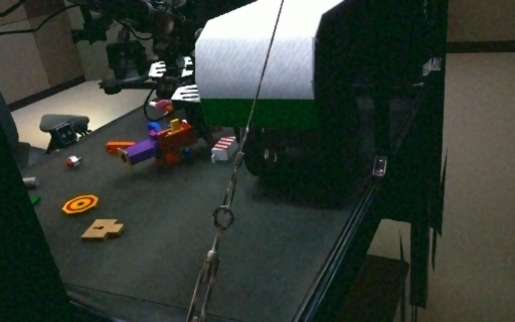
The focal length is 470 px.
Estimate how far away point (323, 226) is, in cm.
66.4
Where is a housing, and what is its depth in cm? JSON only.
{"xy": [137, 153], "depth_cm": 87.2}
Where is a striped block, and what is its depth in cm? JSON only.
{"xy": [224, 145], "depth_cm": 91.6}
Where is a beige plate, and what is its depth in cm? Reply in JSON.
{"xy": [109, 227], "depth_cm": 71.9}
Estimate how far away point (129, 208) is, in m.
0.787
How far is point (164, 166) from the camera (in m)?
0.918
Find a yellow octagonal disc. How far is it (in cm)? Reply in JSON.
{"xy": [91, 200], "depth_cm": 81.7}
